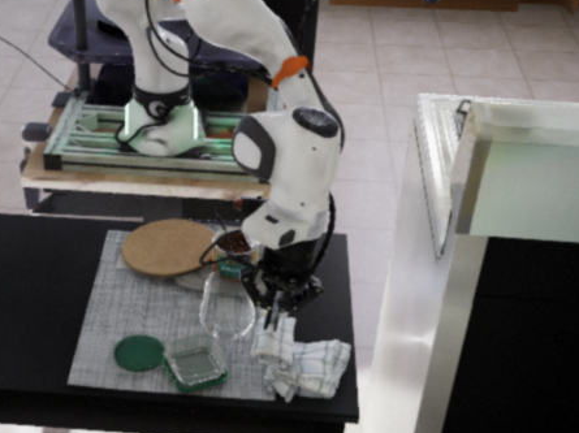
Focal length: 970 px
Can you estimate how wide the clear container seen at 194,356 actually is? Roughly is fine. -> 0.1 m
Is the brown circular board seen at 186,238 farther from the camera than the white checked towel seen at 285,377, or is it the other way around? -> the brown circular board
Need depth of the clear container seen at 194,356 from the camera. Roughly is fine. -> 1.6 m
